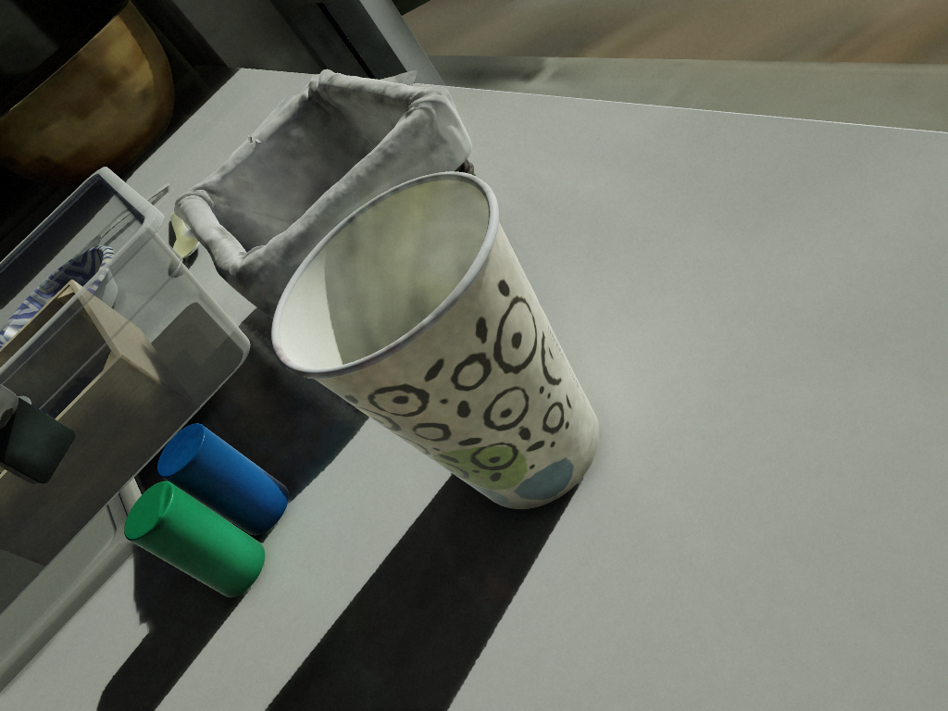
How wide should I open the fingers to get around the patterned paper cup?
7.2 cm
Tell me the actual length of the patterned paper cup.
12.1 cm
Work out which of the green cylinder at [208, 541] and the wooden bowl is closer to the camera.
the green cylinder
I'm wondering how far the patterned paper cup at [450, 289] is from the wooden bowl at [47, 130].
86.8 cm
